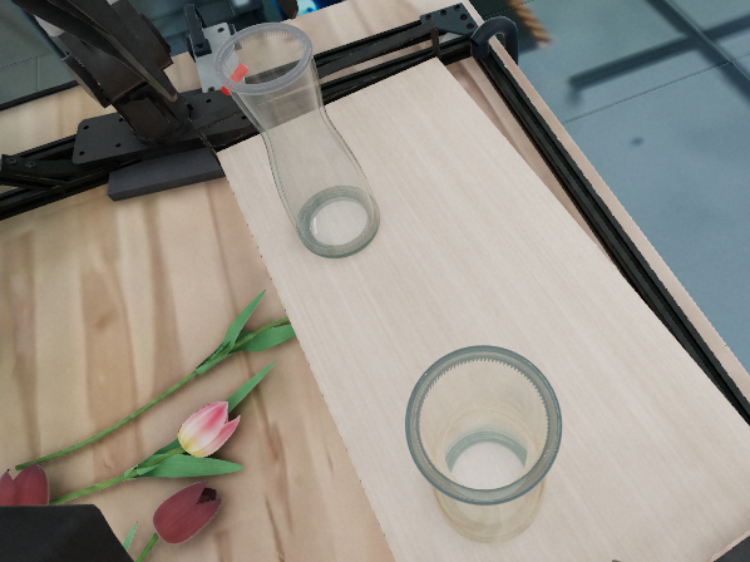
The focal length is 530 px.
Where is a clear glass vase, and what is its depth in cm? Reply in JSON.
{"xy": [276, 104], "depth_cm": 24.6}
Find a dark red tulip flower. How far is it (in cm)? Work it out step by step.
Position in the image: (195, 512)
Edge pixels: (160, 503), (185, 540)
Span in pixels = sqrt((185 - 160)^2 + (540 - 503)^2) = 45 px
Physical span: about 3.3 cm
Distance = focal length * physical span / span in pixels = 530 * 3.3 / 45 = 38.9 cm
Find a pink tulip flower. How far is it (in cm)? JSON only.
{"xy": [206, 432], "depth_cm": 42.4}
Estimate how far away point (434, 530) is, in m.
0.273
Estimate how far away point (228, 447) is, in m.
0.448
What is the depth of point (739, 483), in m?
0.275
